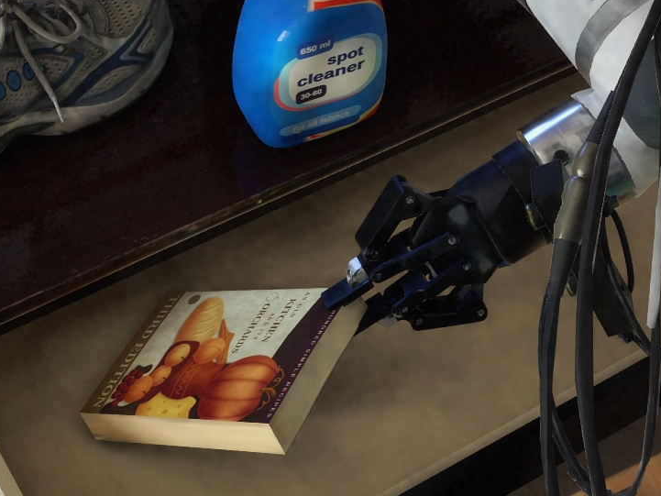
Prompt: From where this photo was taken, how far away is the book seen at (271,359) (cm)?
Response: 96.9

Prompt: the depth at the blue spray bottle seen at (301,70) (cm)?
Response: 101.2

Prompt: How much is the distance from the book seen at (271,359) to the blue spray bottle seen at (301,70) (cm)?
Response: 21.6

Prompt: Which sits in front relative to the camera, the point at (650,408) or the point at (638,268)?
Response: point at (650,408)

Prompt: What is the depth value of the point at (126,489) (cm)?
Response: 103.2

Prompt: Is the separation between the point at (80,460) and the camera under 300 cm?
Response: yes

Prompt: distance camera the point at (99,151)
Answer in cm.
Response: 107.4

Prompt: Give me the range from the camera to the point at (126,392). Answer in cm.
Response: 103.3

